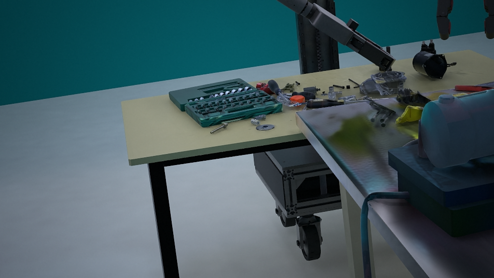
As seen in the photo, which lies farther from the camera: the yellow cloth seen at [409, 112] or the grey cast housing seen at [394, 84]? Tell me briefly. That's the grey cast housing.
How long is the grey cast housing seen at [394, 84] from one end to the other? Tell me briefly. Approximately 0.12 meters.
Which is at a greater distance from the camera, the red handled pliers seen at [472, 88] or the compressor seen at [442, 124]? Tell me briefly. The red handled pliers is the farther one.
